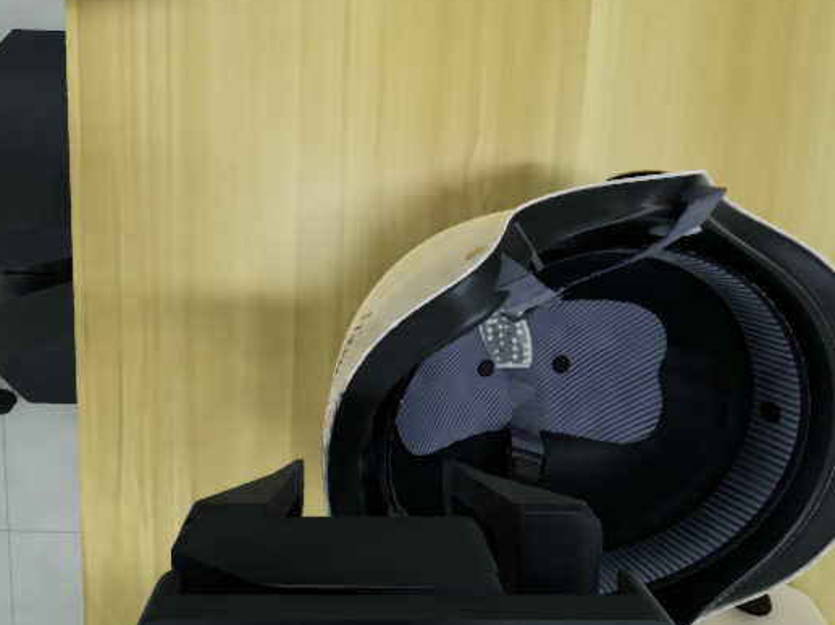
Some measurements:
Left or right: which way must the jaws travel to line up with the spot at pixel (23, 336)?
Left.

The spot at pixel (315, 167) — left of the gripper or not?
Yes.

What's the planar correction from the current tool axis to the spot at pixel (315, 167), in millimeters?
Left by 30 mm and up by 125 mm.

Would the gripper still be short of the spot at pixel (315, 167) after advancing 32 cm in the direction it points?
No.

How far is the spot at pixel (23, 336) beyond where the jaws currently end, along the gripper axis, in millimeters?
186 mm.

